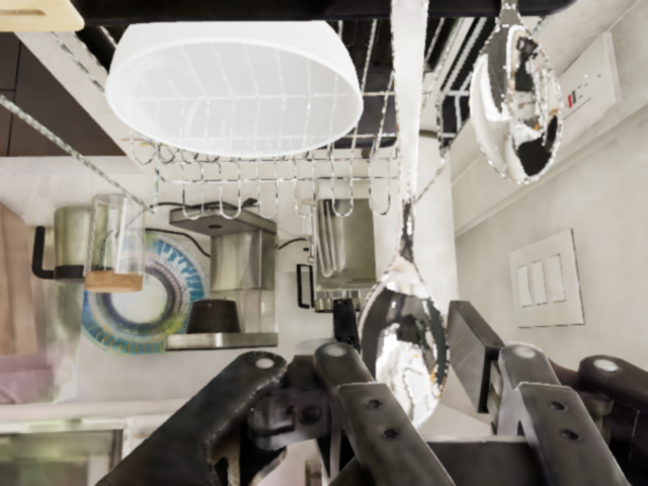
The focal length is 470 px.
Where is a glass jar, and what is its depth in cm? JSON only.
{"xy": [125, 253], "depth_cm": 97.1}
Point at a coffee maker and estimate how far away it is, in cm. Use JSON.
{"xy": [248, 291], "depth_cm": 119.4}
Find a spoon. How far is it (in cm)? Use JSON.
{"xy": [399, 301], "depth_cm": 16.8}
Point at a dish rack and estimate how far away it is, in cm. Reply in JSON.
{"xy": [371, 63], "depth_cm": 44.8}
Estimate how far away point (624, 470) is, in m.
0.114
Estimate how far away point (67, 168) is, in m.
0.891
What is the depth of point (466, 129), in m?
0.737
